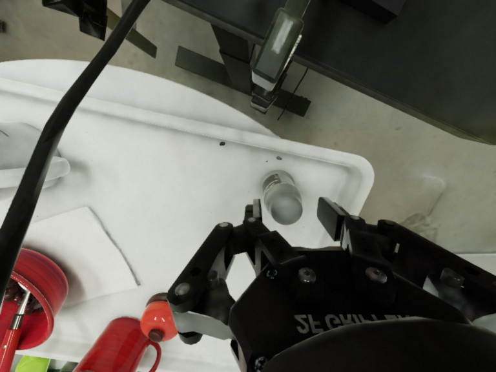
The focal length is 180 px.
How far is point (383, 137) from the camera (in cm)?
89.7
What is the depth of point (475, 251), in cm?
110.4
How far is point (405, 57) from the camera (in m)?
0.133
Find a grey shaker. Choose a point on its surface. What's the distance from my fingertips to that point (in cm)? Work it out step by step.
Where the fingertips would meet: at (288, 206), depth ~ 16.9 cm
Grey shaker: at (277, 179), depth ~ 19.5 cm
Ahead = object depth - fingertip depth = 19.5 - 16.9 = 2.6 cm
Right of the fingertips ~ -0.6 cm
Down from the fingertips ~ -2.7 cm
Straight-line distance = sqrt(ahead**2 + right**2 + down**2) = sqrt(2.6**2 + (-0.6)**2 + (-2.7)**2) = 3.8 cm
